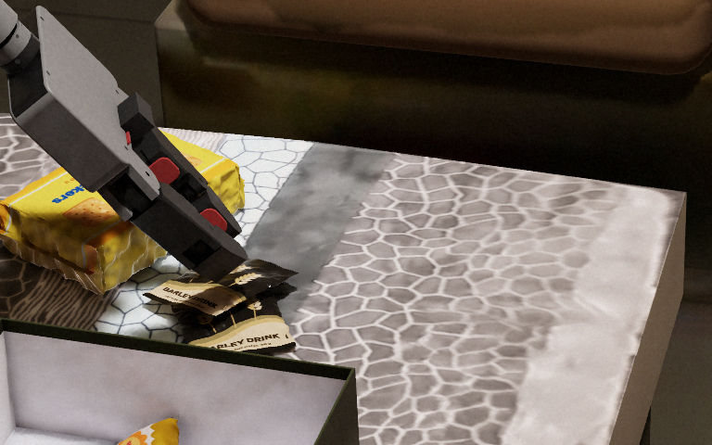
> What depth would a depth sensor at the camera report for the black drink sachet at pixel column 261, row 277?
approximately 2.31m
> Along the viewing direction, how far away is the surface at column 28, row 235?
approximately 2.37m
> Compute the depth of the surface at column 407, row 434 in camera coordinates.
approximately 2.13m
